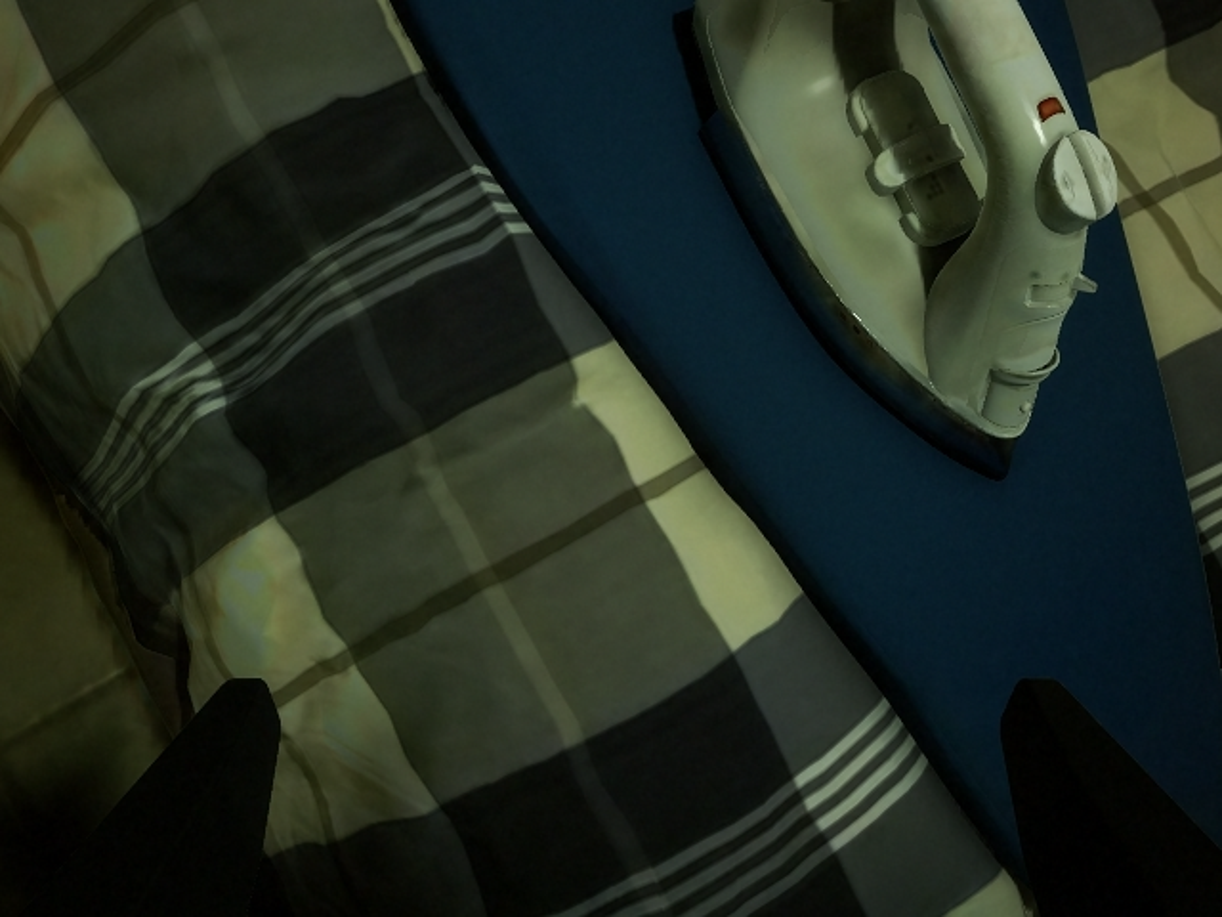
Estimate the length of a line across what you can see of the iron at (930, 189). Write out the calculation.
Actual span ≈ 13.6 cm
Opposite edges: (778, 282), (1069, 106)
Span in pixels = √((1069 − 778)² + (282 − 106)²) = 340 px
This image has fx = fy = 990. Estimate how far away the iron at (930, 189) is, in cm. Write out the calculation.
Depth = focal length × actual span ÷ span in pixels = 990 × 13.6 ÷ 340 = 39.6 cm
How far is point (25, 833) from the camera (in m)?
0.968
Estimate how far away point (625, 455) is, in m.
0.442
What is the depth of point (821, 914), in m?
0.426
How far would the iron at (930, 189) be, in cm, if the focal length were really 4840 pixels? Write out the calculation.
Depth = focal length × actual span ÷ span in pixels = 4840 × 13.6 ÷ 340 = 193.6 cm
